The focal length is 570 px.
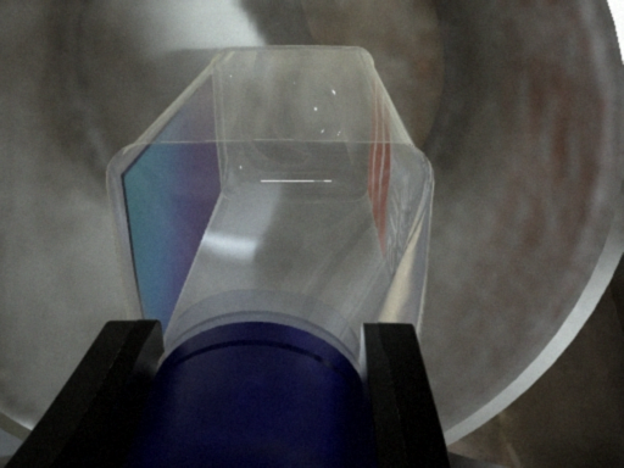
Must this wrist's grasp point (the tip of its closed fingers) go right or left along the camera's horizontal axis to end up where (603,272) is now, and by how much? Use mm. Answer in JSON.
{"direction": "right", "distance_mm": 82}

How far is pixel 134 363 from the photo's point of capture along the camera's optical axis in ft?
0.234

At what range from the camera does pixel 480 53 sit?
0.719 feet

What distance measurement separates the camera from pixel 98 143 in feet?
0.866

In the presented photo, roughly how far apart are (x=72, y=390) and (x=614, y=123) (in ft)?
0.408

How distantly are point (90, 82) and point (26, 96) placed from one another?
0.039 m

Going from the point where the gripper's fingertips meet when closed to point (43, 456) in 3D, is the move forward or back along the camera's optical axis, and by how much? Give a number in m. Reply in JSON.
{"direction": "back", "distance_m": 0.031}

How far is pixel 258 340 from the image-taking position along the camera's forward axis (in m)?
0.073

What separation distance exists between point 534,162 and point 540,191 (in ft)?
0.035

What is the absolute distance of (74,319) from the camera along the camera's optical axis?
202 mm

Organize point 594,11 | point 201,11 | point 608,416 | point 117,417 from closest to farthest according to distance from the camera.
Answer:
point 117,417
point 594,11
point 201,11
point 608,416

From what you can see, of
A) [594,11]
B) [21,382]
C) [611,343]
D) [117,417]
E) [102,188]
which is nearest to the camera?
[117,417]

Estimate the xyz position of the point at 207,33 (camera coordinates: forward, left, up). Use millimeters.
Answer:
(246, 45, 86)

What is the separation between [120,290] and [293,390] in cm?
18.2

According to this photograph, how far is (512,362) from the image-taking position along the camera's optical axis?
0.532 ft

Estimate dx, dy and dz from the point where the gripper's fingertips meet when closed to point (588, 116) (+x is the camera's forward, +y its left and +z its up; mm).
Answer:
(53, -75, 51)

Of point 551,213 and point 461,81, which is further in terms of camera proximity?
point 461,81

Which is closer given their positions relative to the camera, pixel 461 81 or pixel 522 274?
pixel 522 274

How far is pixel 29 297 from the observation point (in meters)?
0.191

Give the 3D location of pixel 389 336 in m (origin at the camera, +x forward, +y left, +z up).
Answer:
(0.077, -0.010, -0.014)

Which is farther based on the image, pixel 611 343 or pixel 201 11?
pixel 611 343

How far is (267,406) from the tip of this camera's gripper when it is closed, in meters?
0.024

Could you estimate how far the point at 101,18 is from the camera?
24.2 centimetres

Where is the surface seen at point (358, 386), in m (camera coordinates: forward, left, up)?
(0.077, -0.006, -0.020)

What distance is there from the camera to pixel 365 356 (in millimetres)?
73

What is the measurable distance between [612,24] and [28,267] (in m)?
0.186

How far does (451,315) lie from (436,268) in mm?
29
